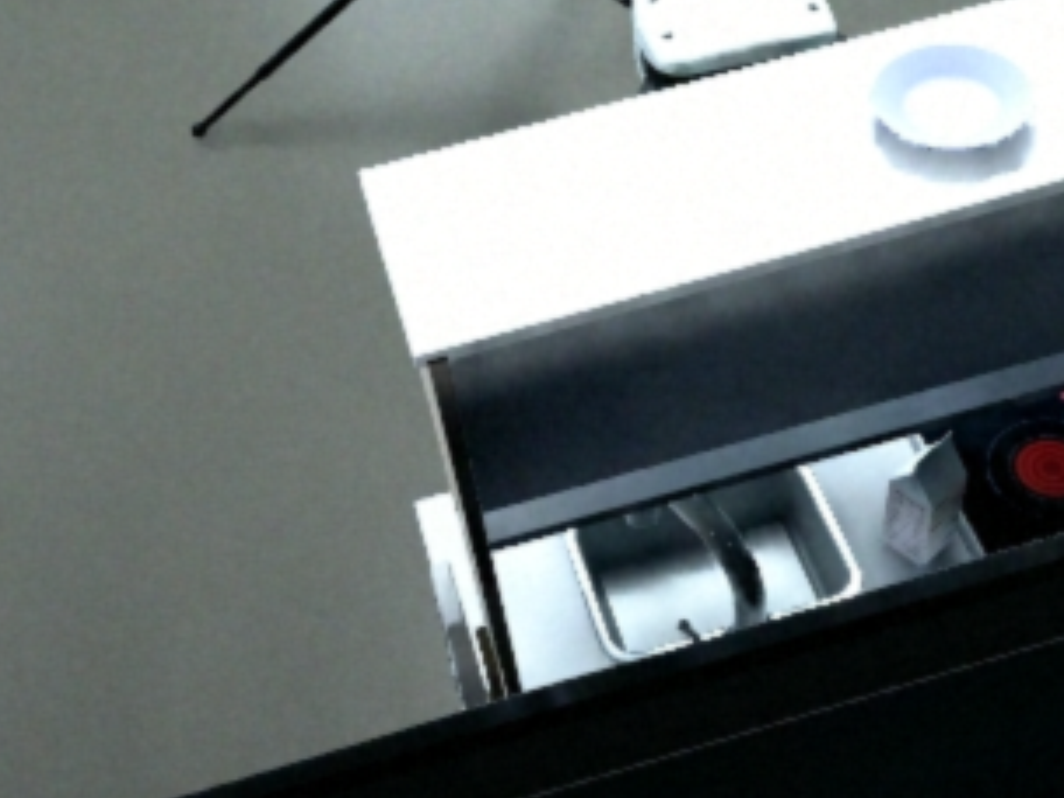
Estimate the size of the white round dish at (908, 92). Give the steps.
Real size ≈ 7.2 cm
Edge pixels: (868, 96), (1036, 96)
Apparent size = 1036 - 868 = 168 px
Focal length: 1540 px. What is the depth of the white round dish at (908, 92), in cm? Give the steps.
Distance = focal length * real size / apparent size = 1540 * 7.2 / 168 = 66.0 cm
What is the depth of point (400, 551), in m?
1.76
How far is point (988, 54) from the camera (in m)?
0.70
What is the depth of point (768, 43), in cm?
82.7
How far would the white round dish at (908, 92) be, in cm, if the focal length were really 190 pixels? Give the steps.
Distance = focal length * real size / apparent size = 190 * 7.2 / 168 = 8.1 cm
